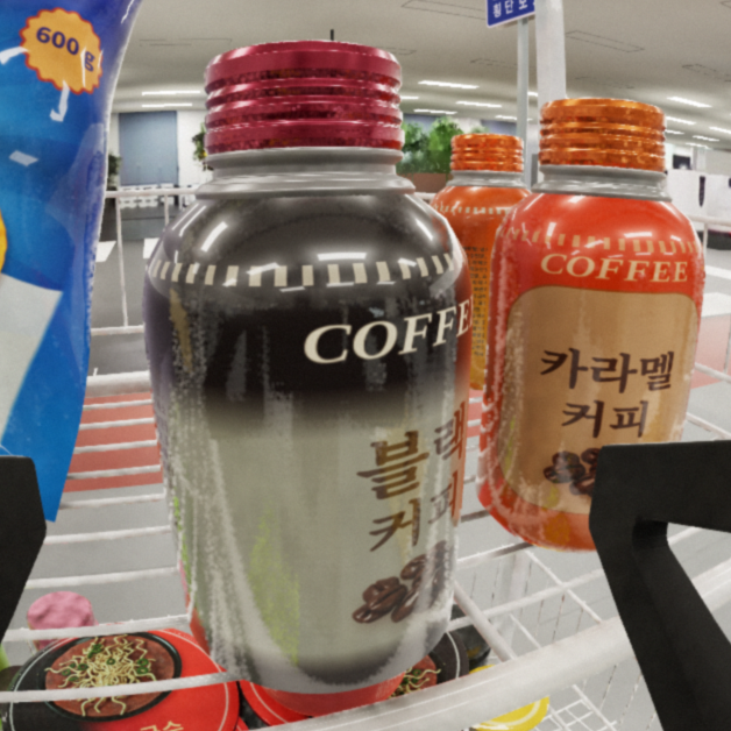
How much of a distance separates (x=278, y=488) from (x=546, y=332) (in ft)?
0.282

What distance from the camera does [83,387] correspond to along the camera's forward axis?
0.191 m

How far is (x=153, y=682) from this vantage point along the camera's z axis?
0.403 ft

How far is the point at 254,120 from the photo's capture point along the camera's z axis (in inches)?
3.57

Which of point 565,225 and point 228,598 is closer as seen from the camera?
point 228,598

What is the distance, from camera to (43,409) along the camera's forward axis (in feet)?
0.597

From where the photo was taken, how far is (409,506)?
0.102 m

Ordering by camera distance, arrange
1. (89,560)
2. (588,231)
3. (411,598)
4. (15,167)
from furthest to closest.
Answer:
(89,560), (15,167), (588,231), (411,598)

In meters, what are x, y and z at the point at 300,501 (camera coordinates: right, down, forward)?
(-0.010, 0.022, 0.095)

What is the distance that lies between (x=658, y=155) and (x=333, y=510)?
126 mm

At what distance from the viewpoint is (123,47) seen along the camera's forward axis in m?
0.217

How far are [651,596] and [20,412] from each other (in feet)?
0.627

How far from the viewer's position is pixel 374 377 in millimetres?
91

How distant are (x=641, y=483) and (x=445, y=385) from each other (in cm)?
3.9

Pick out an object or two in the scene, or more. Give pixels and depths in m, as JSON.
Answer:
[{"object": "orange bottle", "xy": [566, 323], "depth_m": 0.144}]

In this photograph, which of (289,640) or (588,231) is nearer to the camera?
(289,640)

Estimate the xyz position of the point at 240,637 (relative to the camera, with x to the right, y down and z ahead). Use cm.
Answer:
(-2.4, 5.4, 10.8)

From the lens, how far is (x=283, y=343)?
0.086 meters
